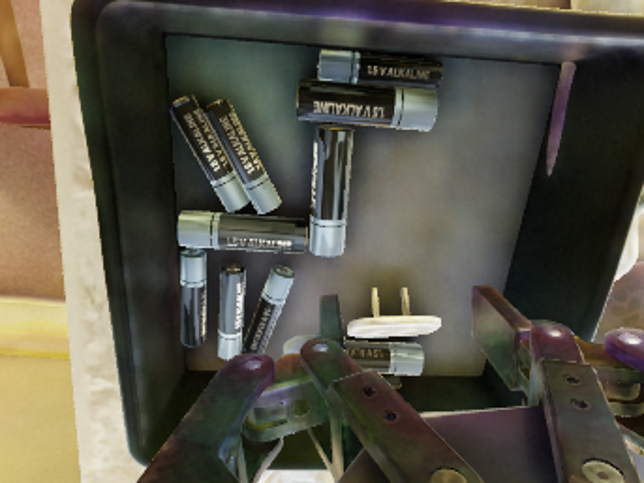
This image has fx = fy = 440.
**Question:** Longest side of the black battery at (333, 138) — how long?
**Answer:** 5.0cm

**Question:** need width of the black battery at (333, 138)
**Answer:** 1.3cm

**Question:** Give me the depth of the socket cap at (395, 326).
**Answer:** 17.5cm

